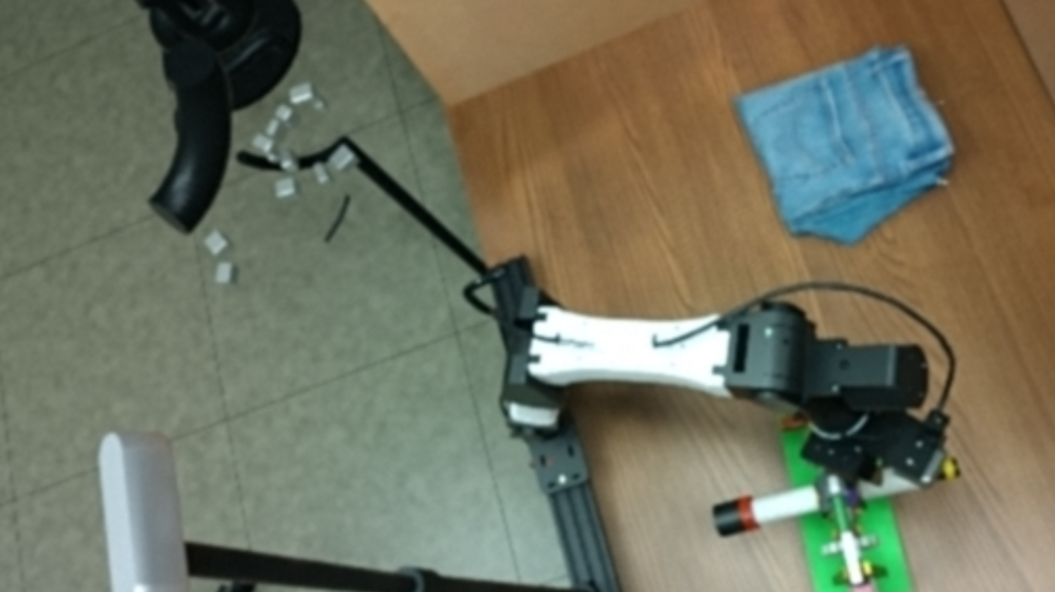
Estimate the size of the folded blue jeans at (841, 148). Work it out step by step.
Real size ≈ 23.3 cm
Opposite edges: (768, 180), (936, 109)
Size in pixels = √((936 - 768)² + (180 - 109)²) = 182 px
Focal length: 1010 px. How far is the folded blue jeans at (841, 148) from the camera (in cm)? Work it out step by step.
Distance from the camera = focal length × real size / size in pixels = 1010 × 23.3 / 182 = 129.3 cm
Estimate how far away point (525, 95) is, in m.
1.543
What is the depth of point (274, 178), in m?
2.521
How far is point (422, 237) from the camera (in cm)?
238.1
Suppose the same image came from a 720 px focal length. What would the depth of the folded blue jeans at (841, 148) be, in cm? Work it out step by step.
Distance from the camera = focal length × real size / size in pixels = 720 × 23.3 / 182 = 92.2 cm
